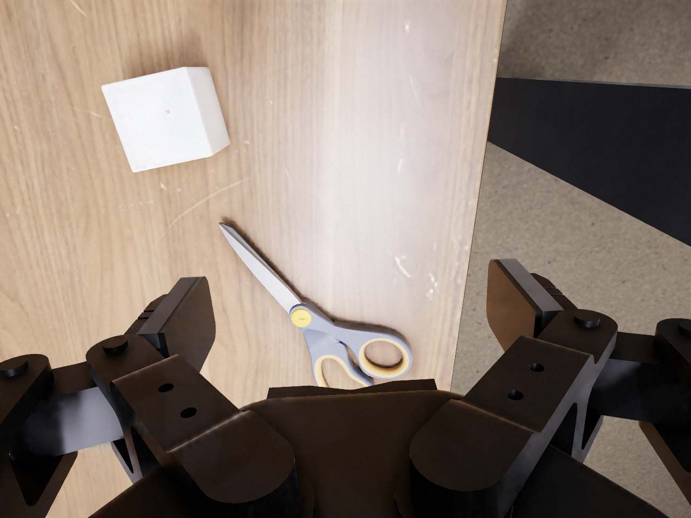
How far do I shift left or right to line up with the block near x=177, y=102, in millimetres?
Roughly 102 mm left for the block near x=177, y=102.
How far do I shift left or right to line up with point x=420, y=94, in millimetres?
Roughly 54 mm right for point x=420, y=94.
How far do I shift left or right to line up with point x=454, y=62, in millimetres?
Roughly 76 mm right for point x=454, y=62.
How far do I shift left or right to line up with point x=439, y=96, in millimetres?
Roughly 67 mm right for point x=439, y=96.
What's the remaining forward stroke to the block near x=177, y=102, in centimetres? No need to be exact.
The block near x=177, y=102: 17 cm.
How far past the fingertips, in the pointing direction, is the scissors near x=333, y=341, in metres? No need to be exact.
Around 0.21 m to go.
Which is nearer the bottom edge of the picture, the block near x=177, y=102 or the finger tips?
The finger tips are nearer the bottom of the picture than the block near x=177, y=102.
